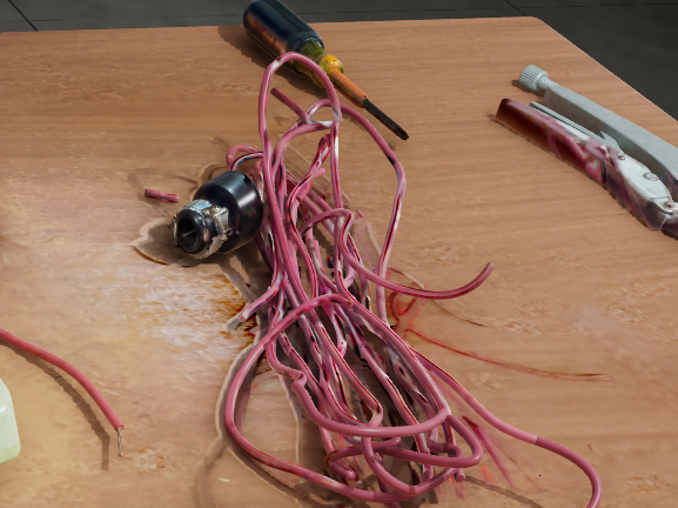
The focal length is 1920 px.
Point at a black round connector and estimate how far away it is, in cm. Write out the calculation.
Pixel: (203, 220)
Edges: (175, 238), (260, 195)
Size in the image = √((260 − 175)² + (238 − 195)²) = 95 px
Physical size ≈ 4.2 cm
Distance = focal length × physical size / size in the image = 1920 × 4.2 / 95 = 84.9 cm
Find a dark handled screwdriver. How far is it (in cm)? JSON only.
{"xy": [274, 25], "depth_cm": 105.0}
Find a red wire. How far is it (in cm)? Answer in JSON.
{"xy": [101, 406], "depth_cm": 72.7}
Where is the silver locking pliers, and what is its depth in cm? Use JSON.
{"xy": [659, 195], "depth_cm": 98.7}
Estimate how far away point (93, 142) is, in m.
0.93
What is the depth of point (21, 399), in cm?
73.1
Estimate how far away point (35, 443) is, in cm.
70.8
